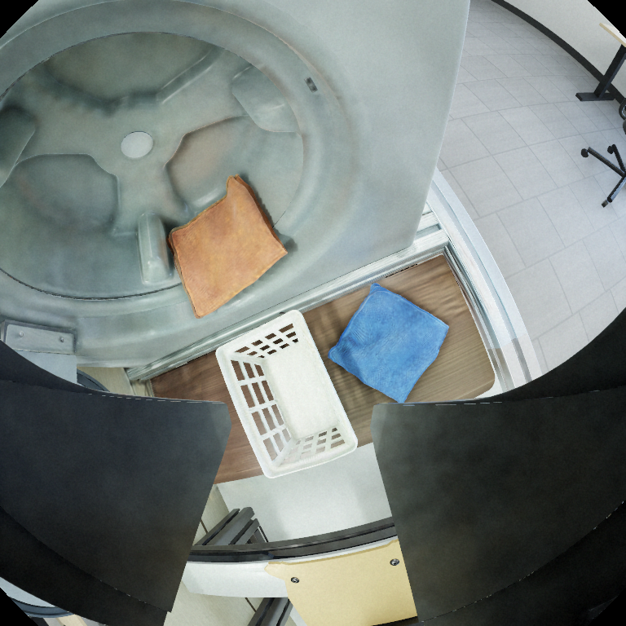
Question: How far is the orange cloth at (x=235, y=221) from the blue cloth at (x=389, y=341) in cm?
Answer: 19.8 centimeters or so.

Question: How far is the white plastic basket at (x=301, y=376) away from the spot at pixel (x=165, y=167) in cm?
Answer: Close to 26.1 centimeters.

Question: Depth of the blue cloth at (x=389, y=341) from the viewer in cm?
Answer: Looks like 30.3 centimeters.

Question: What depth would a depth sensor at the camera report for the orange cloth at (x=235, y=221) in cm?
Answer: The orange cloth at (x=235, y=221) sits about 23.3 centimeters away.

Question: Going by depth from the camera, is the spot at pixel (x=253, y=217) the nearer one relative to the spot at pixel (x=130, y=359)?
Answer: Yes

